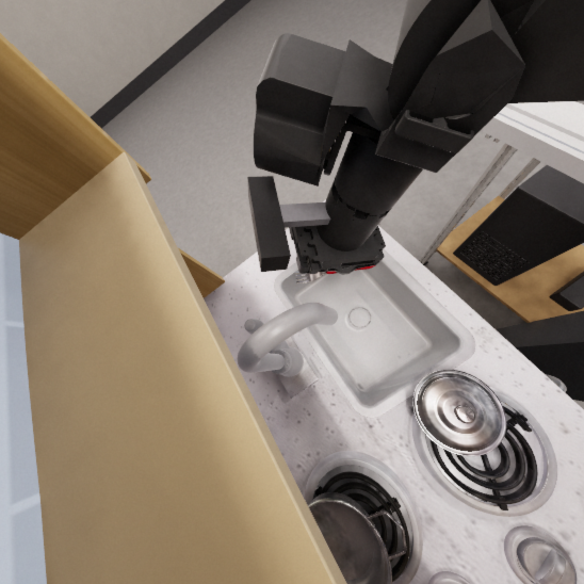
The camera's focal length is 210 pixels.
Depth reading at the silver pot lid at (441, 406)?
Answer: 24.9 cm
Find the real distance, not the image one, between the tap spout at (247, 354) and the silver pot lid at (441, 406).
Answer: 24.3 cm
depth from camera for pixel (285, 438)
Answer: 29.9 cm
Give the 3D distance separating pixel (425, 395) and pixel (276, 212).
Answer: 27.2 cm
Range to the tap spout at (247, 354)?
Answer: 15.3 cm
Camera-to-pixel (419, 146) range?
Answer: 11.0 cm
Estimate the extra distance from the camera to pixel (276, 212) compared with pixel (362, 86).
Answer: 7.4 cm
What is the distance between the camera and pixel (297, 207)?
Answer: 20.1 cm
